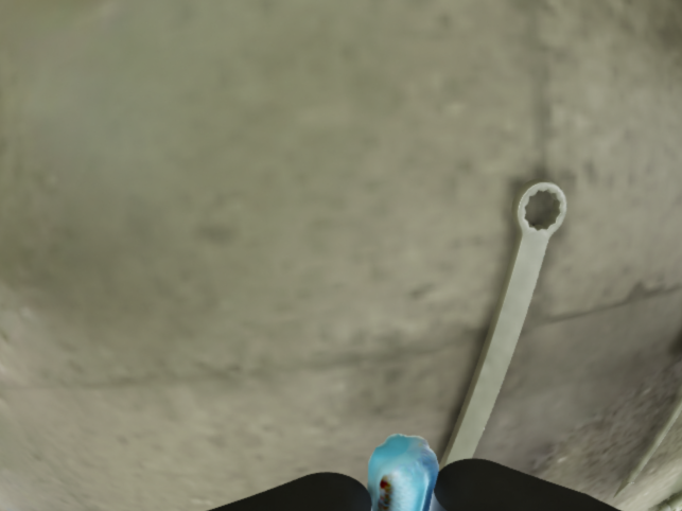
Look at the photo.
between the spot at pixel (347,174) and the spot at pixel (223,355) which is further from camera The spot at pixel (223,355)
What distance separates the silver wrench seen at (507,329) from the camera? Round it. ~17 centimeters
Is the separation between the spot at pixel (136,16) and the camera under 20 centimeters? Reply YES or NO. YES
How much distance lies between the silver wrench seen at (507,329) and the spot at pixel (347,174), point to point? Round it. ~10 centimeters
